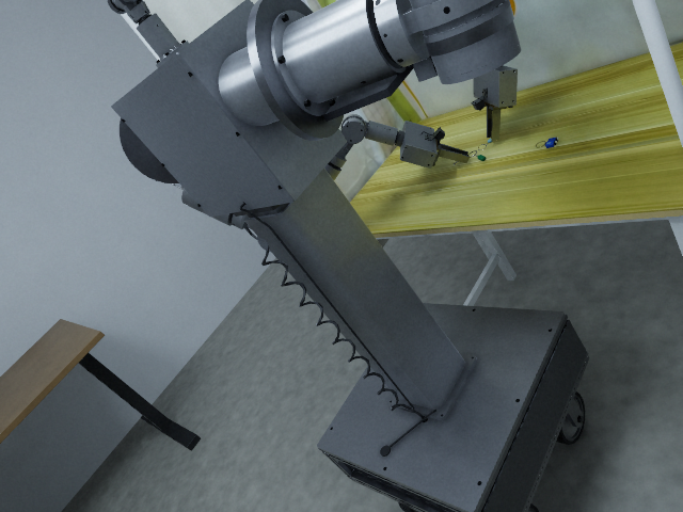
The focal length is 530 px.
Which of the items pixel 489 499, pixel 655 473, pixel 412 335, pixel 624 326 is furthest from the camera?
pixel 624 326

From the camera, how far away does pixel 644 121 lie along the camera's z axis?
1077 mm

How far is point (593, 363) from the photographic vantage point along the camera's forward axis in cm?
160.6

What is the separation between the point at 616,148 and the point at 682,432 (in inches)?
30.03

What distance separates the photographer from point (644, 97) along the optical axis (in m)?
1.14

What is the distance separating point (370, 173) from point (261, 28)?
103.6 centimetres

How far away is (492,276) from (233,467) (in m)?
1.35

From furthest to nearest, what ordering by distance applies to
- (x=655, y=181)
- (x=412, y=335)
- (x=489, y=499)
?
1. (x=412, y=335)
2. (x=489, y=499)
3. (x=655, y=181)

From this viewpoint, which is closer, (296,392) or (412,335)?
(412,335)

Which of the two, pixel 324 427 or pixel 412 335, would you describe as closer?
pixel 412 335

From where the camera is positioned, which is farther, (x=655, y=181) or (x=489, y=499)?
(x=489, y=499)

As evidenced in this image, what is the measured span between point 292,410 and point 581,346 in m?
1.35

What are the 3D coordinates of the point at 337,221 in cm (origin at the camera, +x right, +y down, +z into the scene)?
(-0.8, -7.0, 106.2)

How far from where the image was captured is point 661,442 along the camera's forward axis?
1.33 meters

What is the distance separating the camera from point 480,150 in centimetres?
139.9

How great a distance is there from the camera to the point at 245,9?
33.13 inches

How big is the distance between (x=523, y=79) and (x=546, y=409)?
0.91 metres

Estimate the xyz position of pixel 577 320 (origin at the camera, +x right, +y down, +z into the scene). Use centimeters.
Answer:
(78.8, 21.5, 176.1)

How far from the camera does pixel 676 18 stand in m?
1.19

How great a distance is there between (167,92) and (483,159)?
804mm

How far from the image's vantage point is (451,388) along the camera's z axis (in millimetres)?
1276

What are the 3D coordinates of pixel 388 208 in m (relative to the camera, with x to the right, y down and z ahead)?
(0.131, -0.131, 1.462)

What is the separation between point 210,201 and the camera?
107.7 centimetres
